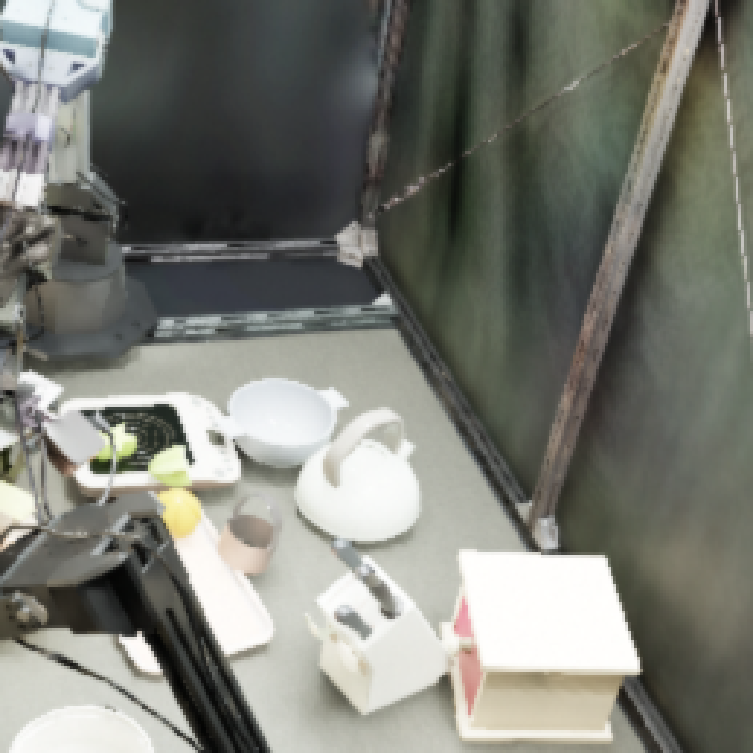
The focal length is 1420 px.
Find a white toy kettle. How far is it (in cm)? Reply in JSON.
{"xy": [364, 475], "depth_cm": 151.1}
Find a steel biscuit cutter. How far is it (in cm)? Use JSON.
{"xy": [260, 527], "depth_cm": 148.6}
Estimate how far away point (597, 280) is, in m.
1.37
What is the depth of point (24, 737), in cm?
119.7
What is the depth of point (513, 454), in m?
1.63
